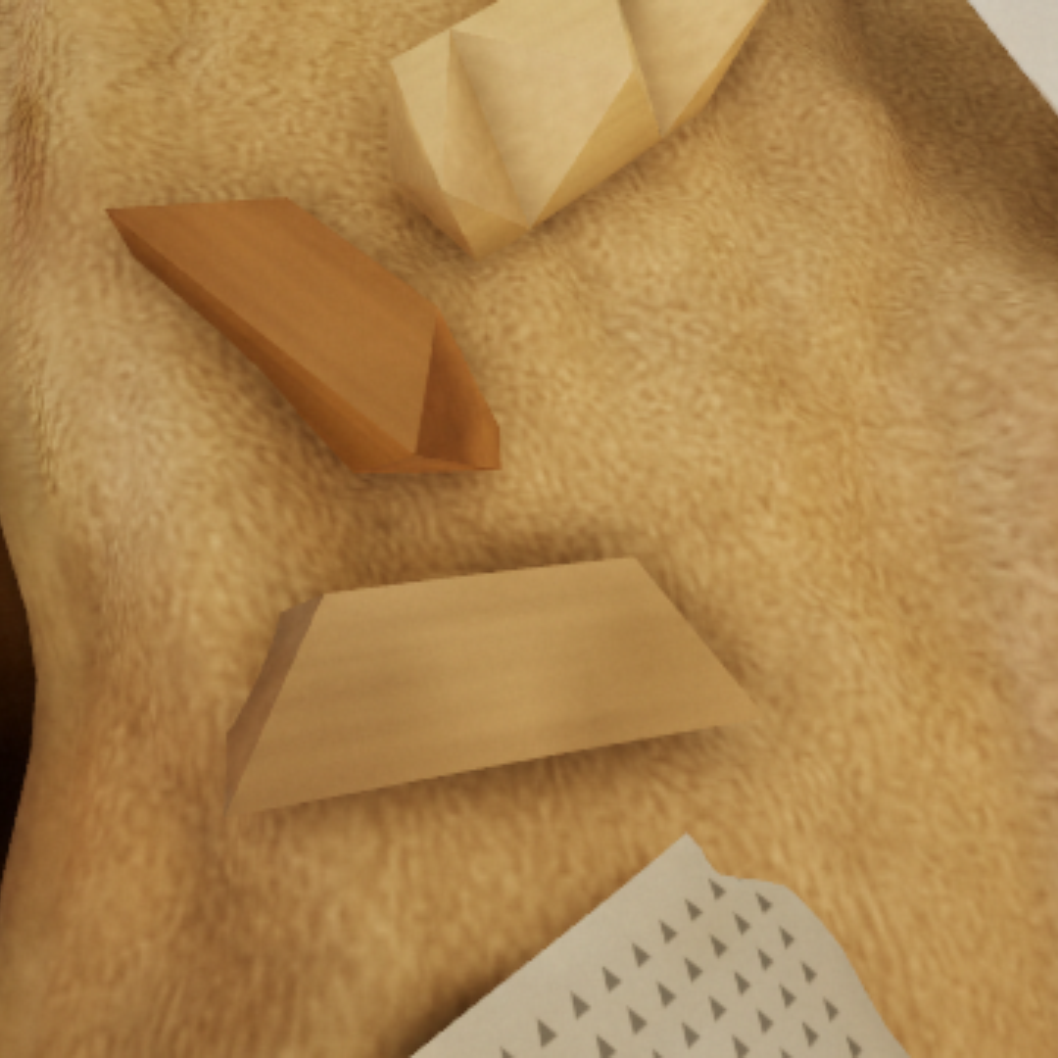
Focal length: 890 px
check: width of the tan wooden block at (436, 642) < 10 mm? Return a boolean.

False

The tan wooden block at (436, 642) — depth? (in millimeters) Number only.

96

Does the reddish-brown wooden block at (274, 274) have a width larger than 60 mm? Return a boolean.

False

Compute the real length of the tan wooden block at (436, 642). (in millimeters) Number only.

52

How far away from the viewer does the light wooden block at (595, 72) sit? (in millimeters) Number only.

135

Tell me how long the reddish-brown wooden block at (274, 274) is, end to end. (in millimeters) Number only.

57

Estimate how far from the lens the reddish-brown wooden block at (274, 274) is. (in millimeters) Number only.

124

